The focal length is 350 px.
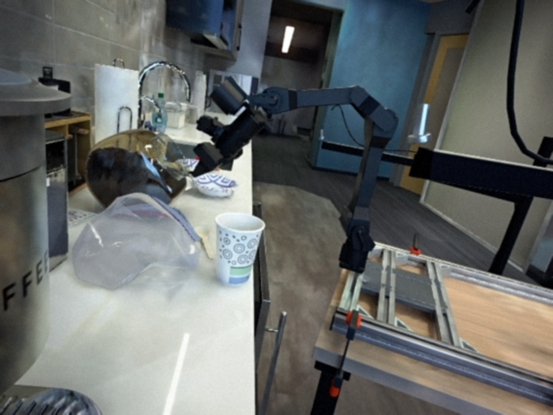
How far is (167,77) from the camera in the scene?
2365 millimetres

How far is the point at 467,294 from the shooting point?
0.966 meters

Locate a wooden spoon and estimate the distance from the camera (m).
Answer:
(200, 232), 0.816 m

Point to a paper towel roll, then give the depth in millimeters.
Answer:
[111, 98], 1143 millimeters

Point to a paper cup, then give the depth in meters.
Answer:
(243, 229), 0.663 meters

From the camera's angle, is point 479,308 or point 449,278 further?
point 449,278

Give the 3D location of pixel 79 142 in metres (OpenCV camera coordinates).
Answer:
(-0.540, -0.179, 0.966)

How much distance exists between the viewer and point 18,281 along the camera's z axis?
0.141 meters

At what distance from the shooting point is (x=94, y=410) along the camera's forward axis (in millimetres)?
318

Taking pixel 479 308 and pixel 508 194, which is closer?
pixel 479 308

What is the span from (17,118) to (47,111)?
0.44 inches

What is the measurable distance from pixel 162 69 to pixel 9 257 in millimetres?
2333

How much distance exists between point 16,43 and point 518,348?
133.5 cm

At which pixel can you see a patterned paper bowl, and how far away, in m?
[212, 186], 1.173 m

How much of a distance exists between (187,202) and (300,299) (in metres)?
1.400

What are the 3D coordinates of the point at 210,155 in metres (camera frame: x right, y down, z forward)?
(-0.139, -0.110, 0.738)

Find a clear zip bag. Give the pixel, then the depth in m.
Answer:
(104,257), 0.579 m

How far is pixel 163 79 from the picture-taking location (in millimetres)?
2283

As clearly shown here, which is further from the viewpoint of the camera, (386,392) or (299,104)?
(386,392)

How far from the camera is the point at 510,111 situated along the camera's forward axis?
298 mm

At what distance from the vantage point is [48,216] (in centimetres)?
54.5

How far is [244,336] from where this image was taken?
0.506 m
